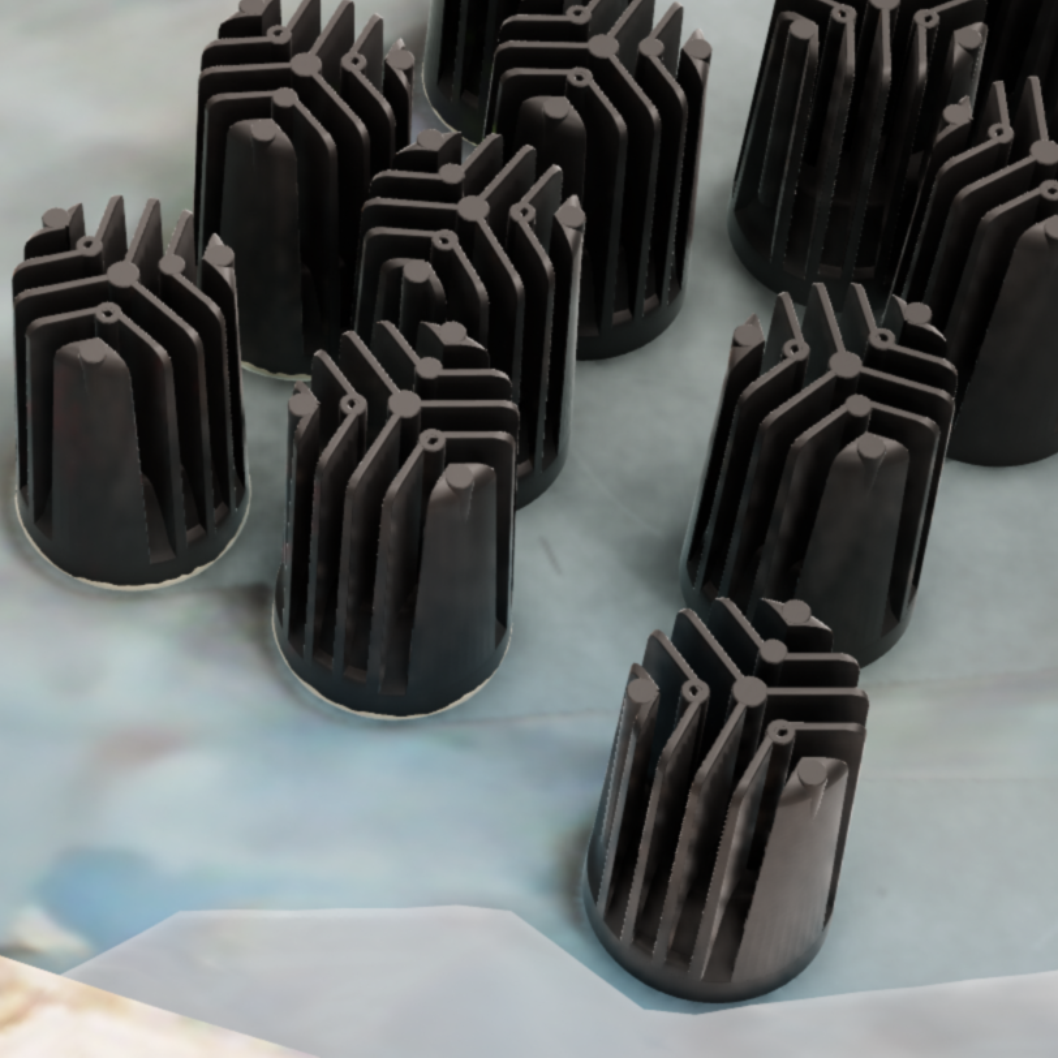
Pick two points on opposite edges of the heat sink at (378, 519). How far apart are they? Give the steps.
Real size ≈ 4.5 cm
Edge pixels: (284, 516), (515, 524)
Size in pixels = √((515 − 284)² + (524 − 516)²) = 231 px
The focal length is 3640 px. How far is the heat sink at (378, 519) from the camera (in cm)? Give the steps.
Distance = focal length × real size ÷ size in pixels = 3640 × 4.5 ÷ 231 = 70.9 cm
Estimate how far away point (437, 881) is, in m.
0.718
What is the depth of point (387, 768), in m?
0.733
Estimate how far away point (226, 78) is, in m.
0.742
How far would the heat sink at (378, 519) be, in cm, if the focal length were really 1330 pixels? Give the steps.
Distance = focal length × real size ÷ size in pixels = 1330 × 4.5 ÷ 231 = 25.9 cm
